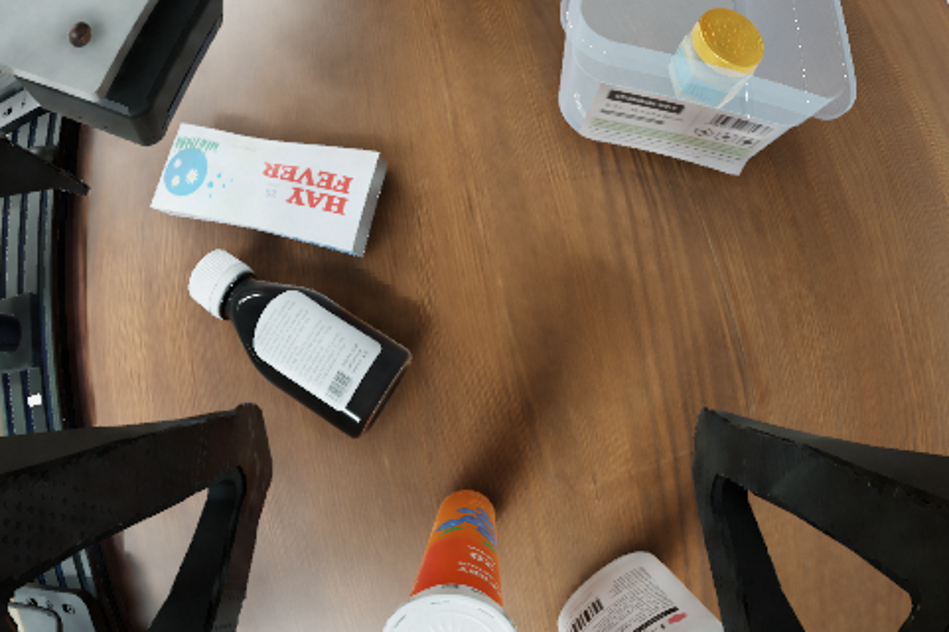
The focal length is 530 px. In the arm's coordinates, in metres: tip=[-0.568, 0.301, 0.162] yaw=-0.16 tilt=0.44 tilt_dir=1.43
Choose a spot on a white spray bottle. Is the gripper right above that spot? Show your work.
White spray bottle: at (624, 619)
Where the gripper would land: (484, 403)
Gap right in the picture ≈ 0.057 m
Gap up in the picture ≈ -0.088 m
Picture right, in the arm's axes = (cos(yaw), sin(yaw)) = (cos(-0.16), sin(-0.16)) = (0.987, -0.159)
Picture up, in the arm's axes = (-sin(yaw), cos(yaw)) = (0.159, 0.987)
Move = gap right × picture right + gap up × picture up = 0.057 × (0.987, -0.159) + (-0.088) × (0.159, 0.987) = (0.042, -0.096) m
Goal = tip + move = (-0.568, 0.301) + (0.042, -0.096) = (-0.526, 0.205) m
Length of the move = √(0.042² + (-0.096)²) = 0.105 m
Lined up (within 0.02 m)? 0.105 ≥ 0.02, so no
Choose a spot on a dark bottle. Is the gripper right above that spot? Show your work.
Dark bottle: at (304, 360)
Where the gripper would land: (484, 403)
Gap right in the picture ≈ -0.078 m
Gap up in the picture ≈ 0.019 m
Picture right, in the arm's axes = (cos(yaw), sin(yaw)) = (cos(-0.16), sin(-0.16)) = (0.987, -0.159)
Picture up, in the arm's axes = (-sin(yaw), cos(yaw)) = (0.159, 0.987)
Move = gap right × picture right + gap up × picture up = -0.078 × (0.987, -0.159) + 0.019 × (0.159, 0.987) = (-0.074, 0.031) m
Goal = tip + move = (-0.568, 0.301) + (-0.074, 0.031) = (-0.642, 0.332) m
Length of the move = √((-0.074)² + 0.031²) = 0.080 m
Lined up (within 0.02 m)? 0.080 ≥ 0.02, so no
